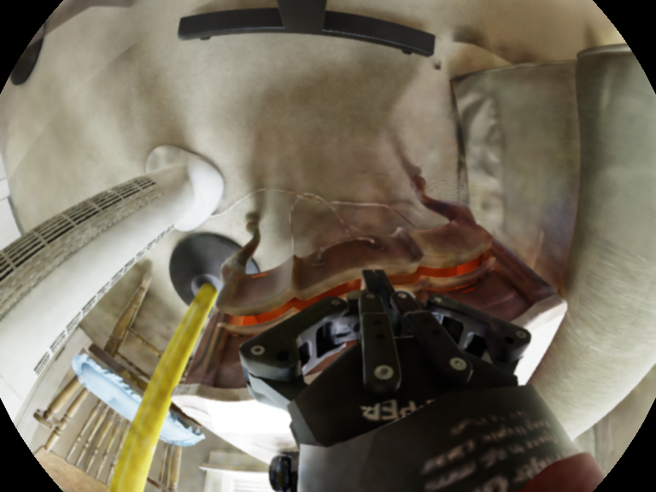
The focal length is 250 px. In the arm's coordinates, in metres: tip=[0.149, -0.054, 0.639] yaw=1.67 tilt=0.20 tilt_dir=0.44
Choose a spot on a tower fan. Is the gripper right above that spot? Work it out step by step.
Tower fan: at (67, 252)
Where the gripper would land: (327, 162)
Offset right in the picture: about -0.370 m
Offset up in the picture: about -0.003 m
Picture right, in the arm's axes = (cos(yaw), sin(yaw)) = (cos(1.67), sin(1.67)) = (-0.099, 0.995)
Picture up, in the arm's axes = (-sin(yaw), cos(yaw)) = (-0.995, -0.099)
Move = offset right * picture right + offset up * picture up = -0.370 * (-0.099, 0.995) + (-0.003) * (-0.995, -0.099) = (0.040, -0.368) m
New position = tip + move = (0.149, -0.054) + (0.040, -0.368) = (0.189, -0.422) m
Distance to move = sqrt(0.040^2 + (-0.368)^2) = 0.370 m
Lined up (within 0.02 m)? 0.370 >= 0.02, so no
